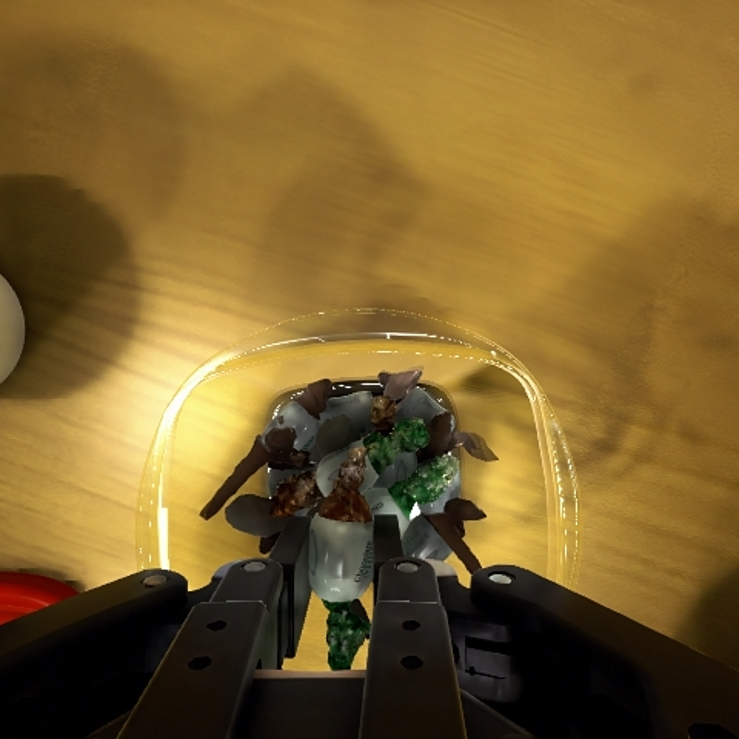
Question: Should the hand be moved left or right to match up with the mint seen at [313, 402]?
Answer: Left.

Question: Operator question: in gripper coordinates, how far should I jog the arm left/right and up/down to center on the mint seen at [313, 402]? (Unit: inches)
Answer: Left by 0.5in, then up by 1.7in.

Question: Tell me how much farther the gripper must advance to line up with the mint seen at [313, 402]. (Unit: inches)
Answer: Approximately 1.3in.

